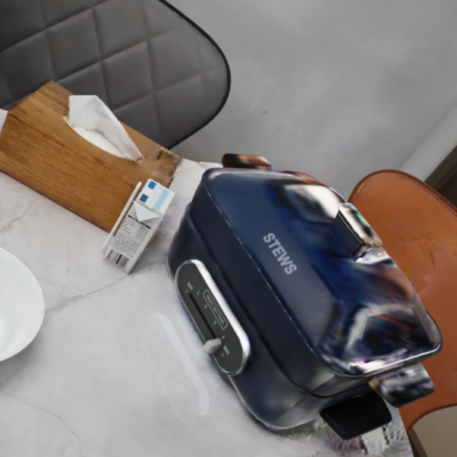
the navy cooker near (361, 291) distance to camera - 69.6 cm.
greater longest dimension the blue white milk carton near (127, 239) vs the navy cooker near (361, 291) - The navy cooker.
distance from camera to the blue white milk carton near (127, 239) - 77.0 cm.
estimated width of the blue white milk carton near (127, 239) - 3.9 cm.
